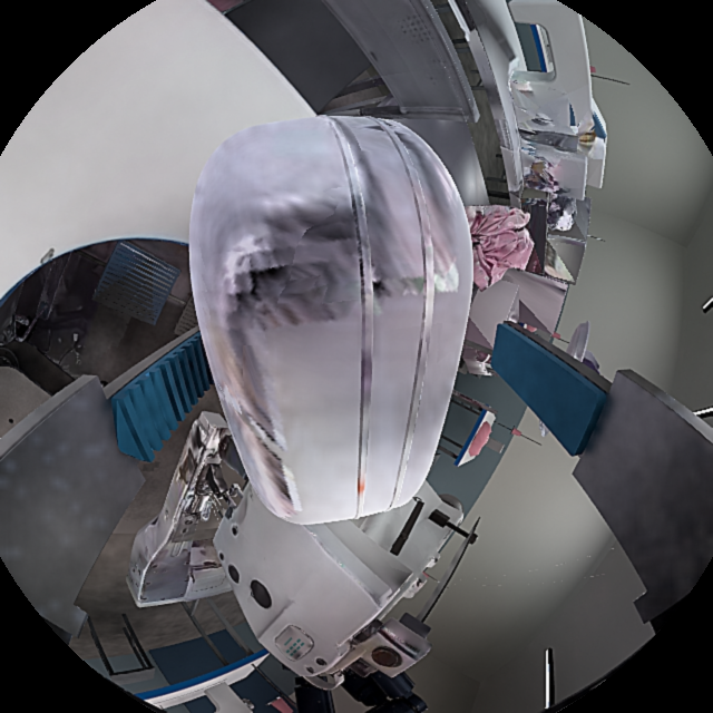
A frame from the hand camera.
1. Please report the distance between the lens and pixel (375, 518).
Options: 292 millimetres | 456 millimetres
292 millimetres
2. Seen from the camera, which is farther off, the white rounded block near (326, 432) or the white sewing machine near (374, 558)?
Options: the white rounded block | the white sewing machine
the white sewing machine
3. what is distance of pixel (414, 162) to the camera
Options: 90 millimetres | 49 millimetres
49 millimetres
